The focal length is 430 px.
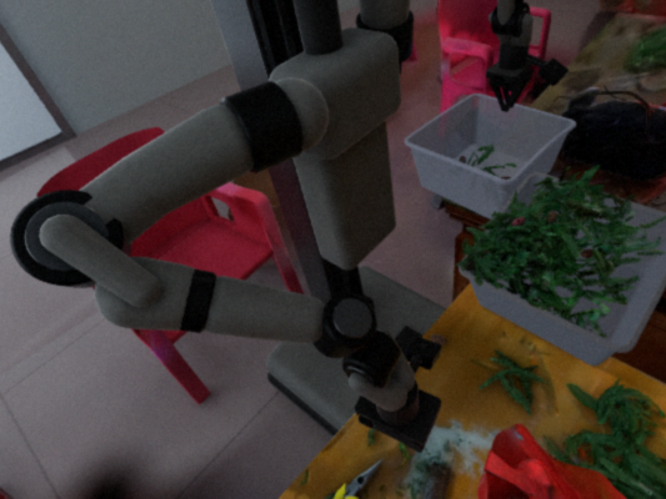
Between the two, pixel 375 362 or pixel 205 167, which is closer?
pixel 205 167

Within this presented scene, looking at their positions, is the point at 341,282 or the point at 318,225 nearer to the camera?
the point at 318,225

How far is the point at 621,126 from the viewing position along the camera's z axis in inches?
40.59

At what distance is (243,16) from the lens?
644 millimetres

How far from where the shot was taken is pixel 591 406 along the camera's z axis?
706mm

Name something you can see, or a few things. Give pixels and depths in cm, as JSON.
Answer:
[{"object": "green branches", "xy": [547, 200], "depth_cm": 70.9}, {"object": "bushy green branch", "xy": [625, 416], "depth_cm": 66.8}]

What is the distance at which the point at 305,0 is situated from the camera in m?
0.571

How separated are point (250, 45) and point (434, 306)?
2.919 ft

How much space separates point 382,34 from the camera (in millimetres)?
642

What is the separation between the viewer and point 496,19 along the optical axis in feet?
2.594

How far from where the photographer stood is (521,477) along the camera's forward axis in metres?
0.483

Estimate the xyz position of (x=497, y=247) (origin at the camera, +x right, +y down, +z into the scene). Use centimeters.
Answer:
(30.0, -0.3, 76.8)

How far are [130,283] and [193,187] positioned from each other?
11.5cm

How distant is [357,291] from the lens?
1150 mm

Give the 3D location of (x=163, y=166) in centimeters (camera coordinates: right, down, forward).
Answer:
(-16.4, -8.1, 42.9)

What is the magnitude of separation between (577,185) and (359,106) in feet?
1.556

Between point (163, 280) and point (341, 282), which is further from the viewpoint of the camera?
point (341, 282)

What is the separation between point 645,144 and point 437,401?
85.6cm
